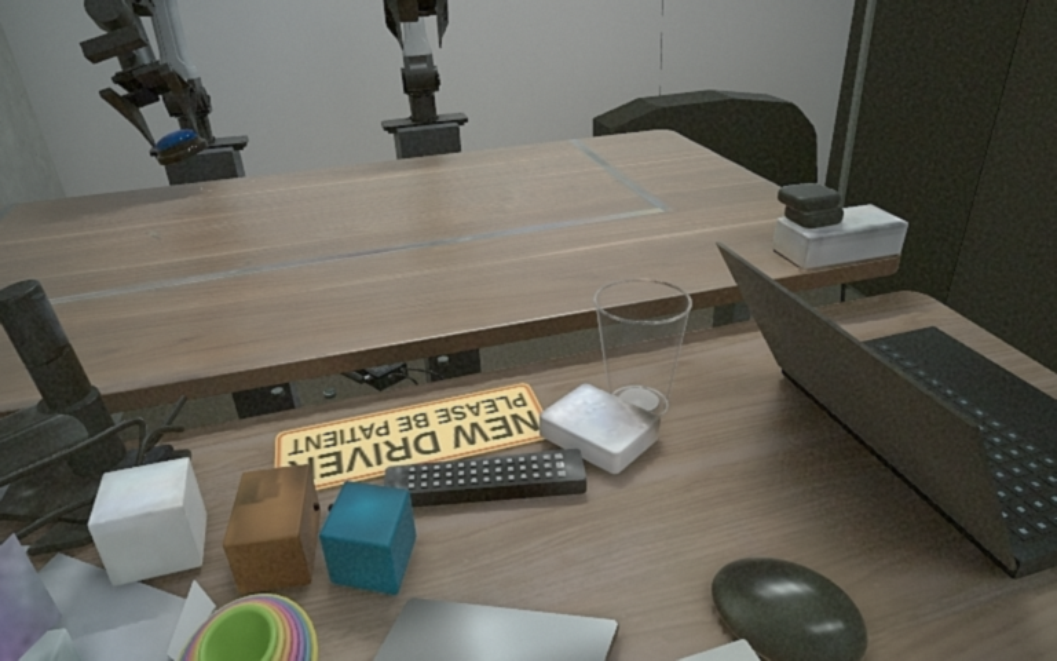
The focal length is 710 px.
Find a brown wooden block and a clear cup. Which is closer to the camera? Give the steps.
Brown wooden block: pixel (269, 511), depth ≈ 55.1 cm
Clear cup: pixel (647, 355), depth ≈ 66.7 cm
Comparison: 55.1 < 66.7
Closer: brown wooden block
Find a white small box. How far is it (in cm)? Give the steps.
Location: (585, 408)
Edges: (553, 403), (646, 450)
Apparent size = √((646 − 553)² + (450 − 403)²) = 104 px
Physical size ≈ 10.0 cm
Distance = focal length × physical size ÷ apparent size = 710 × 10.0 ÷ 104 = 68.3 cm
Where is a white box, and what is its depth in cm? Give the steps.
Location: (158, 500)
Edges: (90, 534), (204, 508)
Apparent size = √((204 − 90)² + (534 − 508)²) = 117 px
Physical size ≈ 9.1 cm
Distance = focal length × physical size ÷ apparent size = 710 × 9.1 ÷ 117 = 55.2 cm
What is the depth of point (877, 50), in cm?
240.9
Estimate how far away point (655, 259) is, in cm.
93.5
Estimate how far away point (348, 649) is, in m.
0.501
